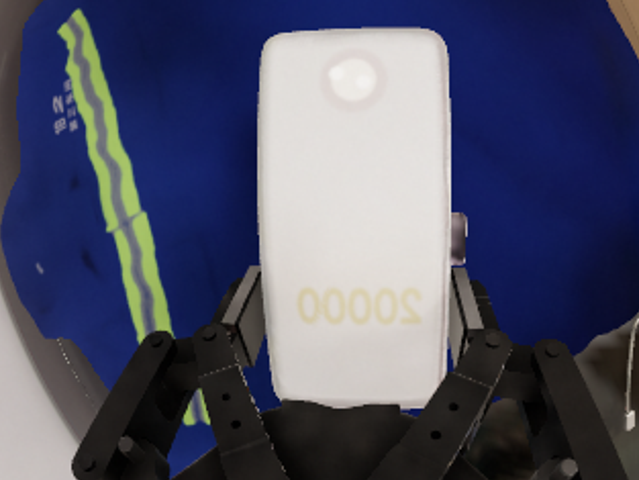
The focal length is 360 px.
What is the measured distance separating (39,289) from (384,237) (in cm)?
46.6

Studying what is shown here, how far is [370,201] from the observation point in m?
0.125

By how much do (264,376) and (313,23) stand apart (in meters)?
0.319

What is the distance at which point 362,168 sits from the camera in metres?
0.124

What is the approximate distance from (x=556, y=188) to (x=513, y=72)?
106 mm

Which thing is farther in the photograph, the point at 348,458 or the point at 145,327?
the point at 145,327

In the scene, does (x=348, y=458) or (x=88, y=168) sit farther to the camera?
(x=88, y=168)

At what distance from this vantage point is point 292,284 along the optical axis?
0.135 m

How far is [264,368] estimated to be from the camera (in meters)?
0.328

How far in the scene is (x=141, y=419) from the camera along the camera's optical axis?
8.9cm

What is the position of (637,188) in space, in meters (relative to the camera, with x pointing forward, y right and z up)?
(0.239, 0.290, 0.042)

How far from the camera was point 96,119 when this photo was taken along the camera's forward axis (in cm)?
32.6

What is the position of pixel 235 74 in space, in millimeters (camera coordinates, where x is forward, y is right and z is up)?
(289, -77, 140)

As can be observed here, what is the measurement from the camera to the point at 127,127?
1.044 ft

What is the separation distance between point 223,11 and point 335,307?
0.292 metres

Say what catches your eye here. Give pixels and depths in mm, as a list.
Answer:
- white charger block [372, 117]: 121 mm

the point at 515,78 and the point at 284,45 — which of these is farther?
the point at 515,78

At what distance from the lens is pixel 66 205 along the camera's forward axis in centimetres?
34.1
